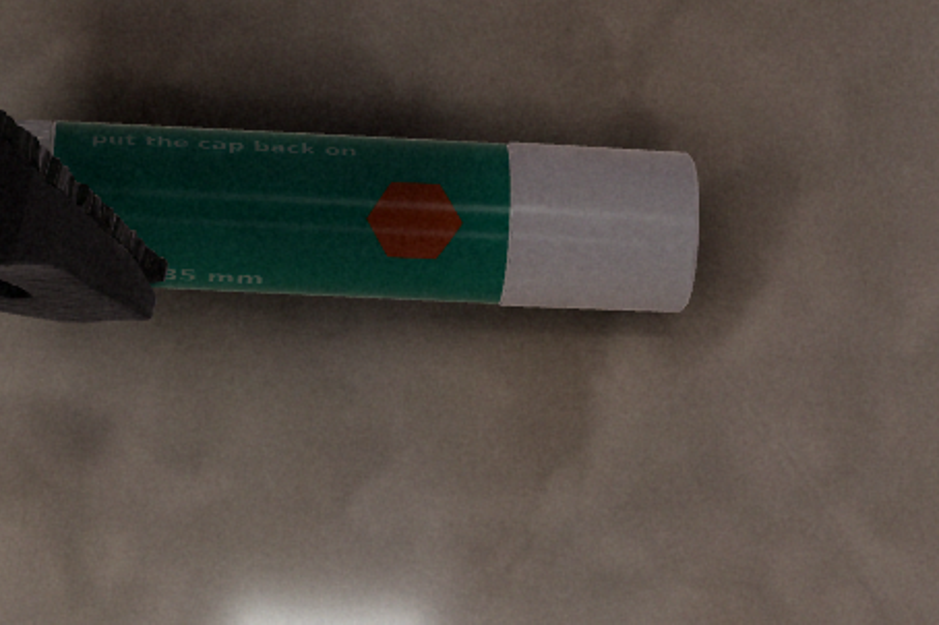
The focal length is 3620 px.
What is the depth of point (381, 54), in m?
0.445
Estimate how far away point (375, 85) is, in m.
0.443
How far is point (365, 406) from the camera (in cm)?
43.1
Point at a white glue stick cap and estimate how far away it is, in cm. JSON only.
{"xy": [586, 239], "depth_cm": 42.0}
